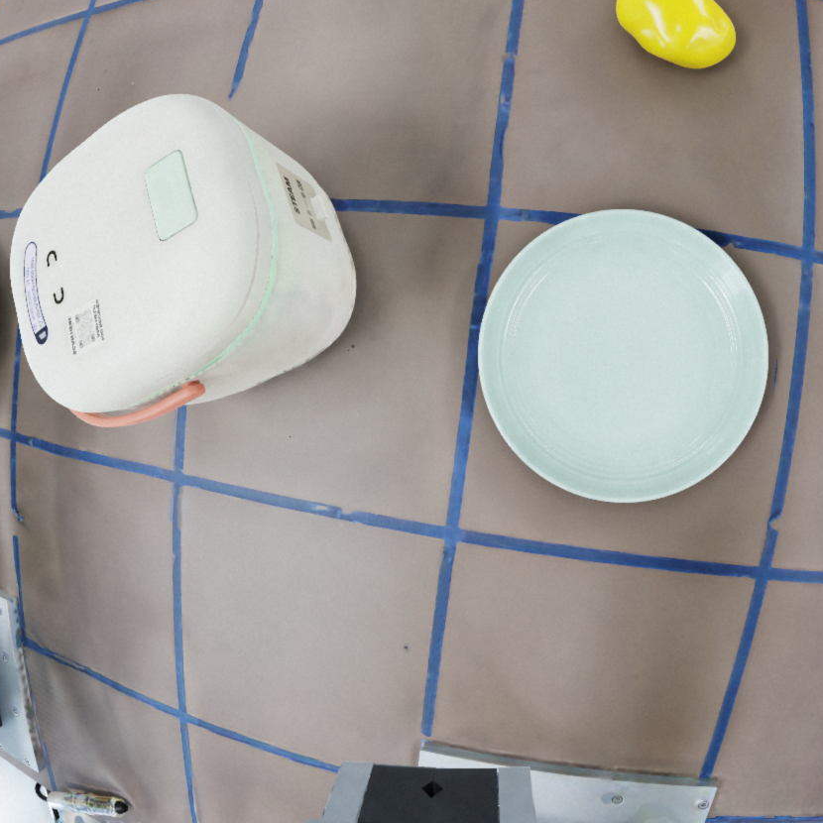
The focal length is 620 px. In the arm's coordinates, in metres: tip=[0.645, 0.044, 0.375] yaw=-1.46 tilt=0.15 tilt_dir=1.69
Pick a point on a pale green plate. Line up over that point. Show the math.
Pale green plate: at (629, 357)
Spot straight below the gripper: (546, 477)
Error right in the picture ≈ 0.056 m
Error up in the picture ≈ 0.081 m
Picture right, in the arm's axes = (cos(yaw), sin(yaw)) = (cos(-1.46), sin(-1.46)) = (0.111, -0.994)
Picture up, in the arm's axes = (-sin(yaw), cos(yaw)) = (0.994, 0.111)
Move = error right · picture right + error up · picture up = 0.056 · (0.111, -0.994) + 0.081 · (0.994, 0.111) = (0.087, -0.047) m
Goal = tip + move = (0.645, 0.044) + (0.087, -0.047) = (0.732, -0.003) m
Length of the move = √(0.087² + (-0.047)²) = 0.099 m
Lined up already (within 0.02 m)? 0.099 ≥ 0.02, so no
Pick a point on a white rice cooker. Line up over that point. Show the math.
White rice cooker: at (172, 299)
Spot straight below the gripper: (546, 477)
Error right in the picture ≈ -0.174 m
Error up in the picture ≈ 0.105 m
Picture right, in the arm's axes = (cos(yaw), sin(yaw)) = (cos(-1.46), sin(-1.46)) = (0.111, -0.994)
Picture up, in the arm's axes = (-sin(yaw), cos(yaw)) = (0.994, 0.111)
Move = error right · picture right + error up · picture up = -0.174 · (0.111, -0.994) + 0.105 · (0.994, 0.111) = (0.085, 0.185) m
Goal = tip + move = (0.645, 0.044) + (0.085, 0.185) = (0.730, 0.229) m
Length of the move = √(0.085² + 0.185²) = 0.204 m
Lined up already (within 0.02 m)? 0.204 ≥ 0.02, so no
